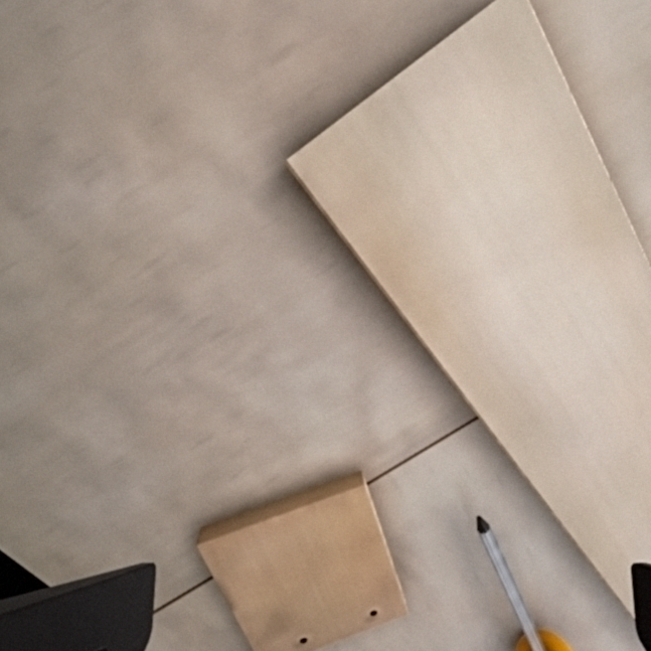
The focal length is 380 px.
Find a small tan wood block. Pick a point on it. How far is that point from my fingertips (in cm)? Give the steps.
Where the fingertips would meet: at (393, 597), depth ≈ 7.9 cm
Small tan wood block: at (303, 541), depth ≈ 15.3 cm
Forward = object depth - fingertip depth = 15.3 - 7.9 = 7.4 cm
Right of the fingertips ≈ -3.0 cm
Down from the fingertips ≈ 4.0 cm
Distance = √(forward² + right² + down²) = √(7.4² + (-3.0)² + 4.0²) = 8.9 cm
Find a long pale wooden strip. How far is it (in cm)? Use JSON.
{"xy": [478, 155], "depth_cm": 11.8}
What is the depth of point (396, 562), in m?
0.176
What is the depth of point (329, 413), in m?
0.149
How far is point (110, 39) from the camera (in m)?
0.106
